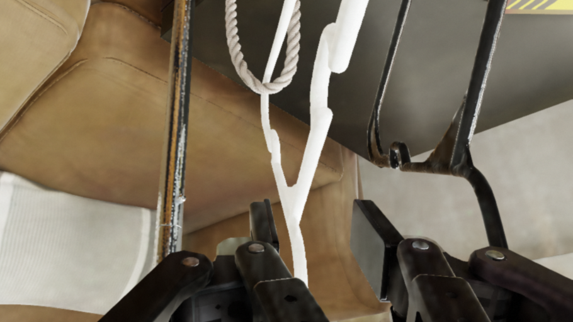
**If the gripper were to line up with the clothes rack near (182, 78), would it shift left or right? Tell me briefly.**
The clothes rack near (182, 78)? left.

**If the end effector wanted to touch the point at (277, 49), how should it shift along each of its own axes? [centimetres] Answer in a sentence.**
The hand-frame displacement from the fingertips to the point at (277, 49) is 0.6 cm right, 5.1 cm up and 20.0 cm forward.

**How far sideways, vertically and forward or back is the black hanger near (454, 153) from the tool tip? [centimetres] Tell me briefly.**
Should be 7.7 cm right, 1.3 cm up and 4.6 cm forward.

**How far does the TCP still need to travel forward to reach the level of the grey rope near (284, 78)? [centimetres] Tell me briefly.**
25.3 cm ahead.

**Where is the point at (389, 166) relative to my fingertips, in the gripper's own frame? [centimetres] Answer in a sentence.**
In the end effector's own frame, reaching the point at (389, 166) takes a move of 9.7 cm right, 3.9 cm down and 17.9 cm forward.

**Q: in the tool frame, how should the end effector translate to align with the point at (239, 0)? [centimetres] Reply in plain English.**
1.8 cm left and 9.3 cm up to line up with the point at (239, 0).

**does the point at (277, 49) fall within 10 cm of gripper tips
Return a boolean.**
False

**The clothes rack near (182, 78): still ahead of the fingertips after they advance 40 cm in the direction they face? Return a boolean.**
False

